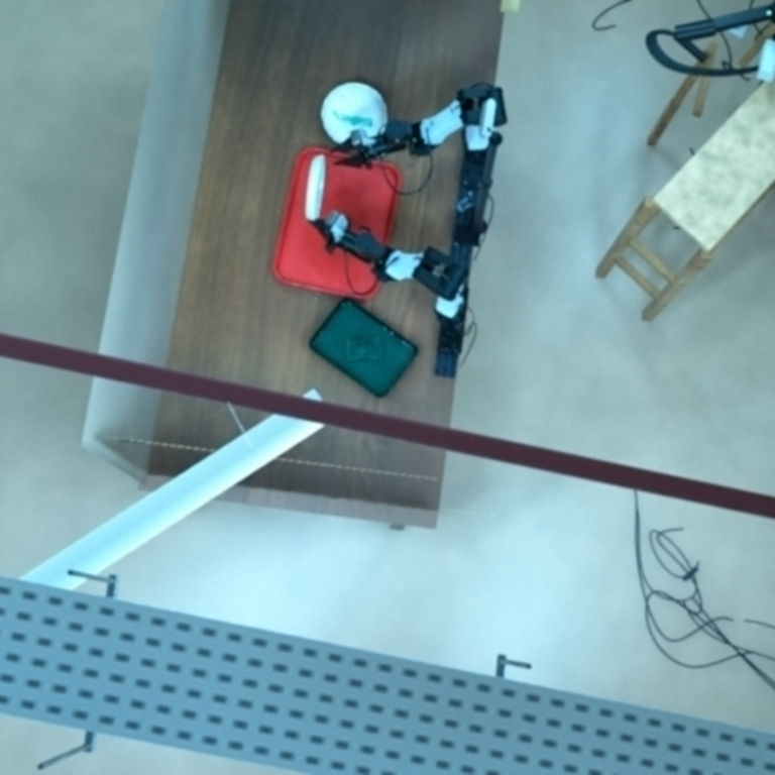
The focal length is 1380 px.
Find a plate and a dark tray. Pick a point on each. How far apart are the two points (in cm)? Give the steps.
Plate: at (314, 202), depth ≈ 366.9 cm
Dark tray: at (331, 340), depth ≈ 388.3 cm
Offset across the image ≈ 36.0 cm
Depth offset = 388.3 - 366.9 = 21.4 cm
Total distance = √(offset across the image² + depth offset²) = √(36.0² + 21.4²) = 41.9 cm
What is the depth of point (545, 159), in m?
4.870
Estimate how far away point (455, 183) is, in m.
4.018
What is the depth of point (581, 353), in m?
4.765
